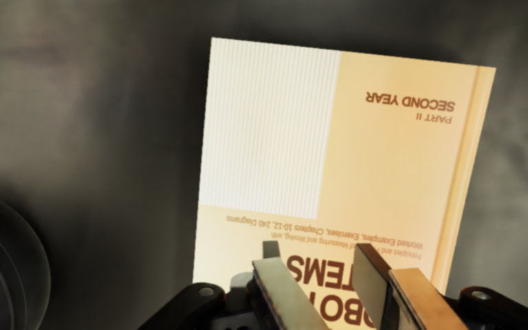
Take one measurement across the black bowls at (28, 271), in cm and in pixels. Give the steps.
Real size ≈ 9.3 cm
Edges: (11, 208), (42, 318)
Apparent size = √((42 - 11)² + (318 - 208)²) = 114 px
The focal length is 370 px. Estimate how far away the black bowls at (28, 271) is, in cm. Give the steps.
Depth = focal length · real size / apparent size = 370 · 9.3 / 114 = 30.2 cm
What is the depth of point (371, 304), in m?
0.144
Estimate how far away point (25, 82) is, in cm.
31.0
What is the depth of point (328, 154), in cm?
25.8
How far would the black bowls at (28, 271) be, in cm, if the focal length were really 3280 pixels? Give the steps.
Depth = focal length · real size / apparent size = 3280 · 9.3 / 114 = 267.6 cm
